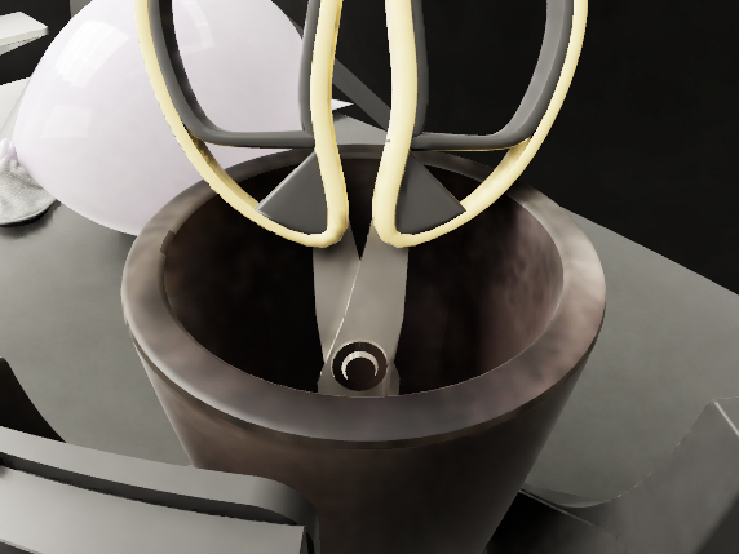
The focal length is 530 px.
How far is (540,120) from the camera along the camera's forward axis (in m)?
0.092

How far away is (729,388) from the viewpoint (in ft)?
0.749

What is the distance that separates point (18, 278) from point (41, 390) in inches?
4.15

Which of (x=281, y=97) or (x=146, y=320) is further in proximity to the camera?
(x=281, y=97)

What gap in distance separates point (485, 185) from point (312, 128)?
35mm

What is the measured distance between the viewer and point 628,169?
0.644 meters

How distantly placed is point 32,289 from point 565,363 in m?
0.303

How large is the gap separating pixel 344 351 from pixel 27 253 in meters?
0.296

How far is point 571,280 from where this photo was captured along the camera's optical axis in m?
0.077

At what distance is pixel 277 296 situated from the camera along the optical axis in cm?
12.5

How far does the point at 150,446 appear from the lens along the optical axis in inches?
7.63

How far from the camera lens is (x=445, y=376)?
13.8 cm

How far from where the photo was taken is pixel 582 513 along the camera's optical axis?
0.263ft

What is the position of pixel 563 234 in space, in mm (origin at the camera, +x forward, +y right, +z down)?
(88, 34, -7)

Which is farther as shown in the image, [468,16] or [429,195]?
[468,16]

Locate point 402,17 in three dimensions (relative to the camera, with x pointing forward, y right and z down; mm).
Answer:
(84, 6, -45)

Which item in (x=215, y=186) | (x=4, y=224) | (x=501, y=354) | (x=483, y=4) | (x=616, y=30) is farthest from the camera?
(x=483, y=4)
